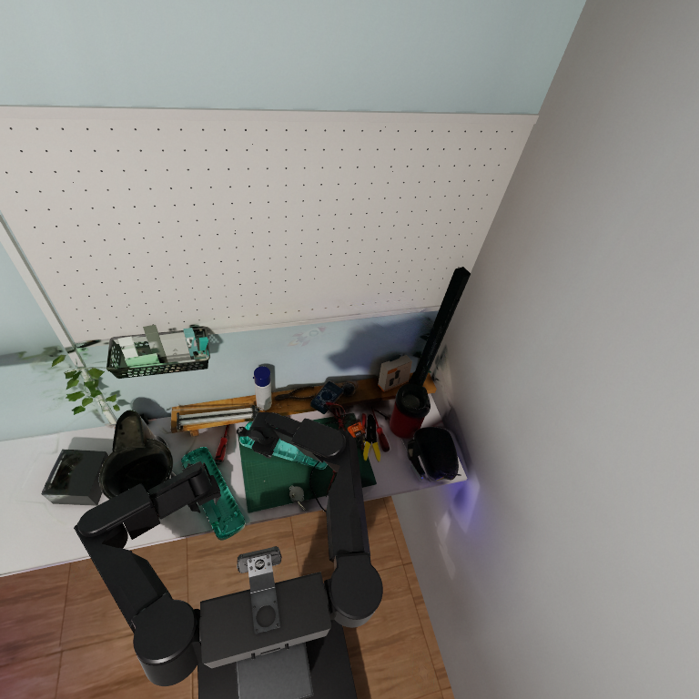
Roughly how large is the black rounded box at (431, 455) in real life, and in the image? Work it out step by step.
Actual size ≈ 19.6 cm
Endpoints: (426, 427), (437, 480)
Apparent size = √((437 − 426)² + (480 − 427)²) = 54 px
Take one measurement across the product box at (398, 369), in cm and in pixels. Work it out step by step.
Actual size ≈ 13.9 cm
Endpoints: (378, 378), (411, 364)
Apparent size = √((411 − 378)² + (378 − 364)²) = 36 px
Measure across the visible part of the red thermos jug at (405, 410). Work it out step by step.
Actual size ≈ 12.0 cm
Endpoints: (394, 408), (426, 415)
Apparent size = √((426 − 394)² + (415 − 408)²) = 33 px
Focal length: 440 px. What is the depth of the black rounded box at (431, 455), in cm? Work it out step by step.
Depth = focal length × actual size ÷ apparent size = 440 × 19.6 ÷ 54 = 159.7 cm
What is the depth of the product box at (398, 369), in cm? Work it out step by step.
Depth = focal length × actual size ÷ apparent size = 440 × 13.9 ÷ 36 = 169.9 cm
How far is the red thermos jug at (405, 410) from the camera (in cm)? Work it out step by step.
Depth = focal length × actual size ÷ apparent size = 440 × 12.0 ÷ 33 = 160.0 cm
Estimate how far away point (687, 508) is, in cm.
80.3
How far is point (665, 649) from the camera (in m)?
0.884
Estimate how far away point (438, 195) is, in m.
1.157
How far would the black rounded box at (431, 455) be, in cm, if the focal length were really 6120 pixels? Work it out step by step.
Depth = focal length × actual size ÷ apparent size = 6120 × 19.6 ÷ 54 = 2221.3 cm
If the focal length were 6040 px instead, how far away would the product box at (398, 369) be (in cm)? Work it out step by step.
Depth = focal length × actual size ÷ apparent size = 6040 × 13.9 ÷ 36 = 2332.1 cm
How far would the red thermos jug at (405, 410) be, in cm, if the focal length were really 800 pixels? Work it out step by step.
Depth = focal length × actual size ÷ apparent size = 800 × 12.0 ÷ 33 = 290.9 cm
